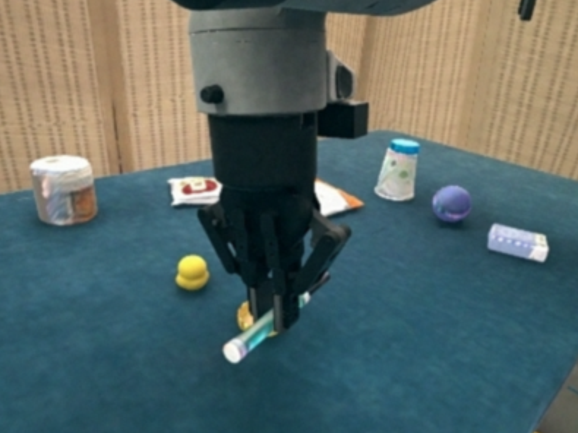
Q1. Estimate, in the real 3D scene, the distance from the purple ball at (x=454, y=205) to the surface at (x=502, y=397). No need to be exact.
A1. It's about 14 inches.

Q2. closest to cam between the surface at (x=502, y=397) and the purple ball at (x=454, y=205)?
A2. The surface at (x=502, y=397) sits closer.

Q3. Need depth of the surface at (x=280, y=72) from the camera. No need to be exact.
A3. Maybe 10 inches.

